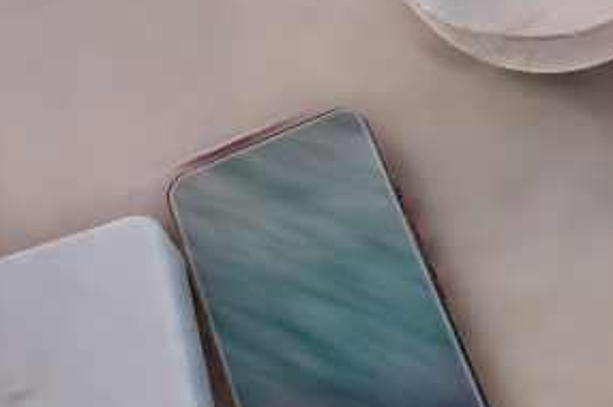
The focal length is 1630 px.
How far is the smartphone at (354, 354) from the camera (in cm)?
52.1
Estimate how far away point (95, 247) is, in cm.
54.4
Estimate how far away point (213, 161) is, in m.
0.573
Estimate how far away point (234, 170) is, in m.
0.569
